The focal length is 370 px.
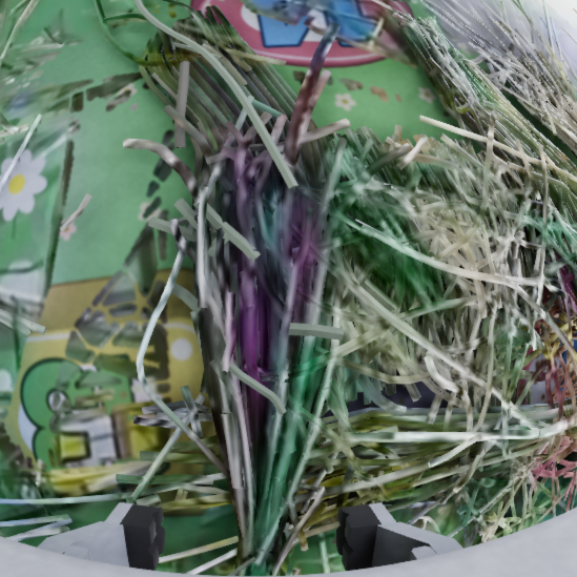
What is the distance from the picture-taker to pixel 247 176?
137mm

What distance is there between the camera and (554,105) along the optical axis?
19.0 cm

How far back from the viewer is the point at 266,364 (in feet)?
0.467

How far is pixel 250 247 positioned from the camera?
5.39 inches

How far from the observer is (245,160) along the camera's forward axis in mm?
144

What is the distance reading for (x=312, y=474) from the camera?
0.478 ft

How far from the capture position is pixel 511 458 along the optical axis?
0.463 ft

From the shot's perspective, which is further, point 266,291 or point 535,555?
point 266,291

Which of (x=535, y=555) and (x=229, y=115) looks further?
(x=229, y=115)

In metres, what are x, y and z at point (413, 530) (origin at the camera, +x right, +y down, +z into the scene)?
(0.038, 0.068, 0.086)

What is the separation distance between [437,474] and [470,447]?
0.069 feet

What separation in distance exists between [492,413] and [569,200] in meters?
0.134

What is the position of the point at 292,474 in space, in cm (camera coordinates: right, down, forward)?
(0.3, 7.8, 14.1)

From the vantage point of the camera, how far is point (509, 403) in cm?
14.4

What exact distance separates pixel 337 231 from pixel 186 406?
3.99 inches

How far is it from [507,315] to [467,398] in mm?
43

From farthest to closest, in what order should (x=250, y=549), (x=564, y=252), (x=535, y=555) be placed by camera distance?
(x=564, y=252), (x=250, y=549), (x=535, y=555)

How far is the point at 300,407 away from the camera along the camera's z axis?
139 millimetres

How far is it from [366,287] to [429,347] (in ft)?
0.122

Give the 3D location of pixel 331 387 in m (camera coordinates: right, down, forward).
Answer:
(0.018, 0.040, 0.146)

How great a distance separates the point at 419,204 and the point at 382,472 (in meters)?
0.127

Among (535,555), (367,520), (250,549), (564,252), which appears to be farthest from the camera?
(564,252)
